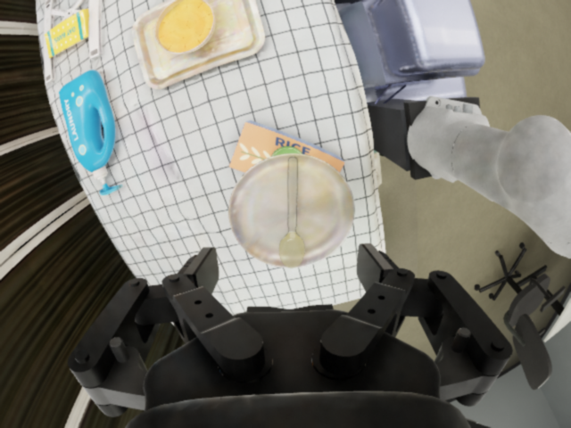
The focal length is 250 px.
* **lateral correction for the spot at (x=249, y=240):** left
* **the spot at (x=260, y=160) lateral side relative to the gripper:** left
* **distance, fingertips to the spoon at (x=288, y=245) (inches):** 6
* **EE-frame delta to the spot at (x=466, y=181) (inches; use signs: + is right and up and forward):** (11, 1, 7)
